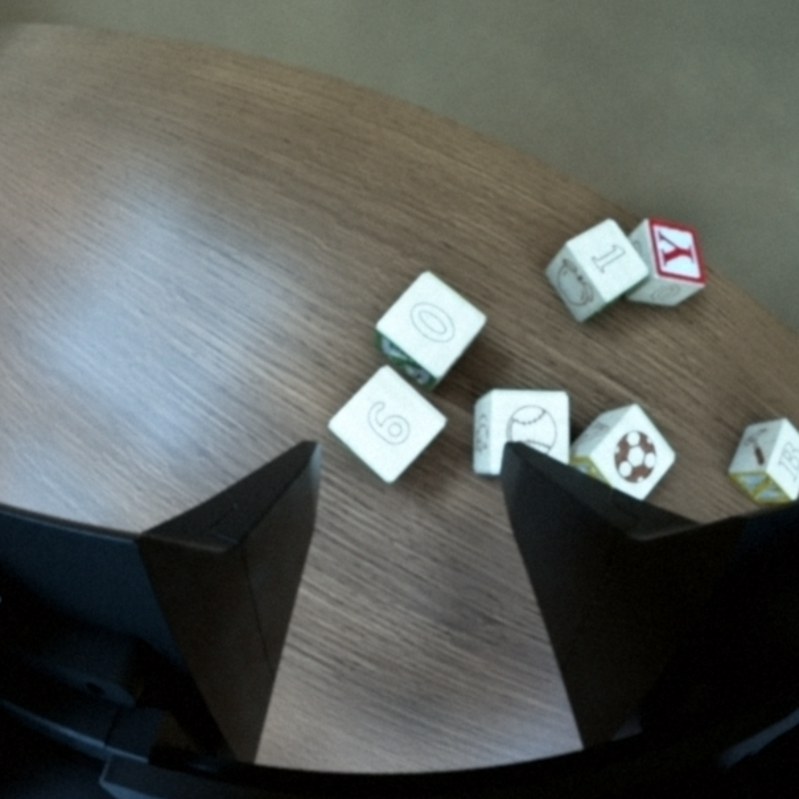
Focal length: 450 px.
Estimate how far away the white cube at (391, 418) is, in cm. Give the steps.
Physical span: about 3.0 cm
Edges: (358, 455), (416, 392)
Span in the image = sqrt((416 - 358)^2 + (455 - 392)^2) = 86 px
Depth = focal length * physical span / span in the image = 450 * 3.0 / 86 = 15.7 cm
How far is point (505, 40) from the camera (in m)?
0.16
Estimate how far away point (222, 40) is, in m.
0.23
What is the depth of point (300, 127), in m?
0.22
